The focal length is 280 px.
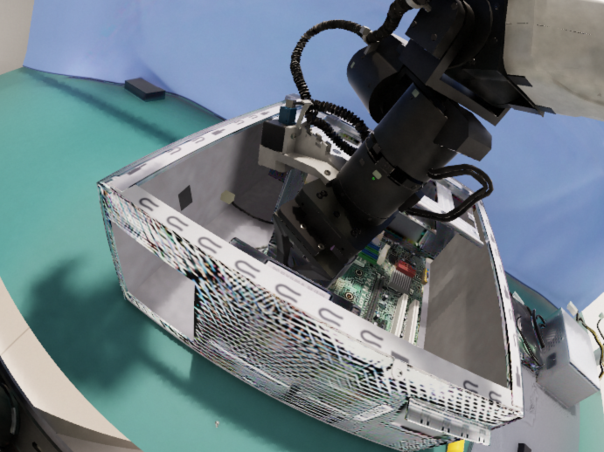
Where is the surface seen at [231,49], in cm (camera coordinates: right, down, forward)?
(-16.2, -41.1, 54.9)

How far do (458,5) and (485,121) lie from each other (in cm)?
44.0

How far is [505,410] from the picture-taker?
130 millimetres

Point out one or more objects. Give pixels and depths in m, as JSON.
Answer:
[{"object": "grey power supply", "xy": [562, 377], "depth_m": 0.296}, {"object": "black rectangular block", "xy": [132, 85], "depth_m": 0.628}]

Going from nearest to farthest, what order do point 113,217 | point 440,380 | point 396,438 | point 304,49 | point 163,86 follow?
1. point 440,380
2. point 113,217
3. point 396,438
4. point 304,49
5. point 163,86

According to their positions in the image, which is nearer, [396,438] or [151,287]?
[396,438]

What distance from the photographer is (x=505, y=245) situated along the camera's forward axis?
0.54m

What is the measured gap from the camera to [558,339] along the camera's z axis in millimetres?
346

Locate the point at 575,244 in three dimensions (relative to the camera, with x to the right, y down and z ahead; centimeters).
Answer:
(67.2, 3.9, 45.6)

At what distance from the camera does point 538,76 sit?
81mm

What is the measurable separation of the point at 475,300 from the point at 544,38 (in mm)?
288

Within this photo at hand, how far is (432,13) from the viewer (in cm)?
11.0

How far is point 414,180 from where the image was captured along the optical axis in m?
0.19

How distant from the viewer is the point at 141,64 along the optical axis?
648 millimetres

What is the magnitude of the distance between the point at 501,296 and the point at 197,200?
34.2 cm

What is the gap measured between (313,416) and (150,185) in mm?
269

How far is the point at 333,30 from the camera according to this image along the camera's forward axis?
17.71 inches
